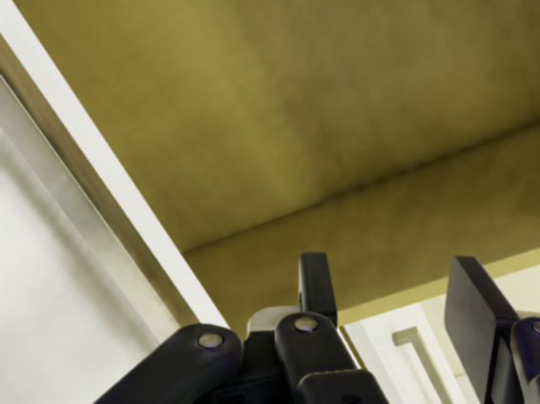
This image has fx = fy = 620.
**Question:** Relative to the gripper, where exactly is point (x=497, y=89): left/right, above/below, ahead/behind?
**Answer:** Right 5.0 inches, up 0.2 inches, forward 11.9 inches

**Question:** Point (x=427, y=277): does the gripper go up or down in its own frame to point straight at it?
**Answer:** Down

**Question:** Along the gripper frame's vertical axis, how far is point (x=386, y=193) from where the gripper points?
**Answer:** Down 2.9 inches

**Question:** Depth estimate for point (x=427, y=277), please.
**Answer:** 14.7 inches

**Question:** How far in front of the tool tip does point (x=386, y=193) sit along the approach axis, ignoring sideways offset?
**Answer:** 11.8 inches

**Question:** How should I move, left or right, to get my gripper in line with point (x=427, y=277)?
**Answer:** Right

